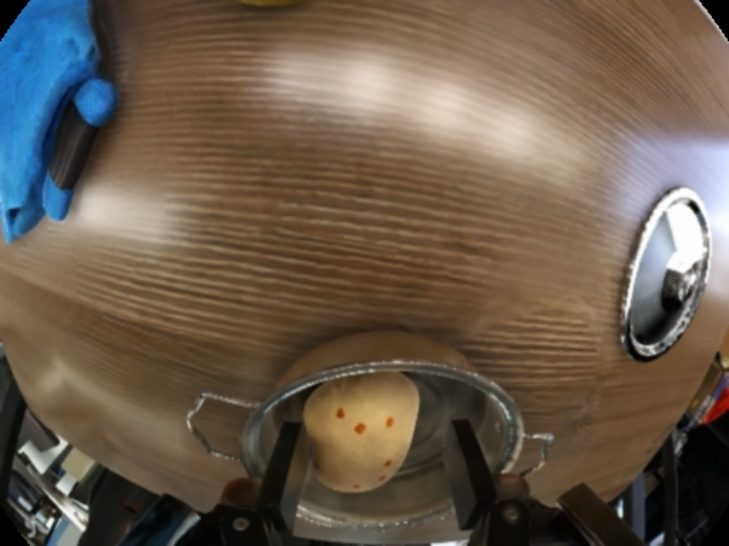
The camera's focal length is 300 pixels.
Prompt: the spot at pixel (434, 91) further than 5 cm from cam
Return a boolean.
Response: true

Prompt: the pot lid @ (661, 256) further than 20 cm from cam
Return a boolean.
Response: false

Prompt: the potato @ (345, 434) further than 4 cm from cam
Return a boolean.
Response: true

